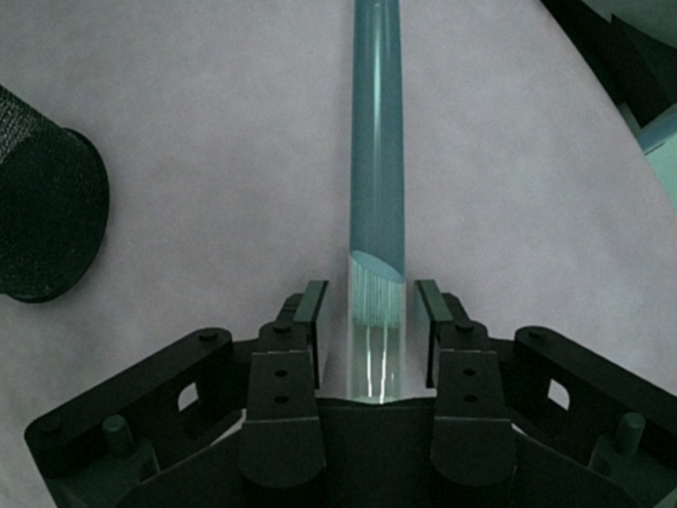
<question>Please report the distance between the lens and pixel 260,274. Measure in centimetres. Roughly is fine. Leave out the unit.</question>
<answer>17</answer>
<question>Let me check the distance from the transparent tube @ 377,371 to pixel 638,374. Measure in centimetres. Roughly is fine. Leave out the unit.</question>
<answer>11</answer>
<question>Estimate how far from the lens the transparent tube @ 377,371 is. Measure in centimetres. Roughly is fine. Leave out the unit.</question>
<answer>14</answer>
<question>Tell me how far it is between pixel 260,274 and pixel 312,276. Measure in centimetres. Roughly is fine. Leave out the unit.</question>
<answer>2</answer>
